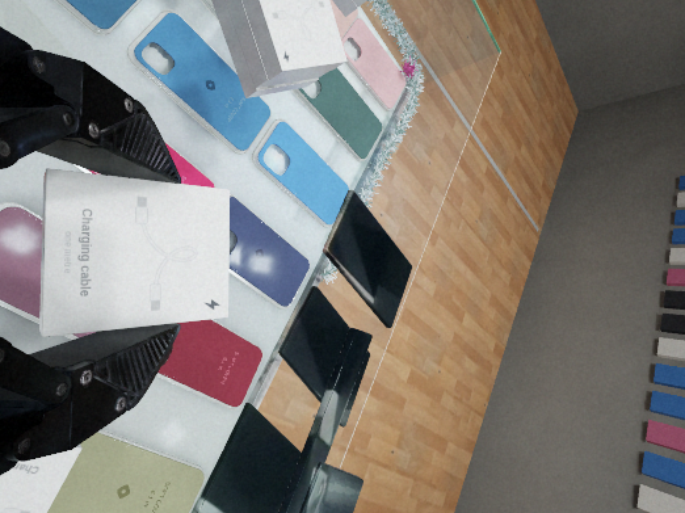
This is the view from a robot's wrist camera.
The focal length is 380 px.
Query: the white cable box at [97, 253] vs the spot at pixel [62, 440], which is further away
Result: white cable box at [97, 253]
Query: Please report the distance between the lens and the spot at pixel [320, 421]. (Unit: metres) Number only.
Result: 0.31
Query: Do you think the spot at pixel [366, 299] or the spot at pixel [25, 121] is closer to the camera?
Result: spot at pixel [25, 121]
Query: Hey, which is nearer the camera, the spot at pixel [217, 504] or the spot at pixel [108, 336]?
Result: spot at pixel [108, 336]
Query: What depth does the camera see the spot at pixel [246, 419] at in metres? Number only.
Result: 0.28
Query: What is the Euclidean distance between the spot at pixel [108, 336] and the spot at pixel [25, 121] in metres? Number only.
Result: 0.09
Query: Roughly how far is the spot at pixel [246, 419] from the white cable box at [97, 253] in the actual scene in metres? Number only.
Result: 0.18
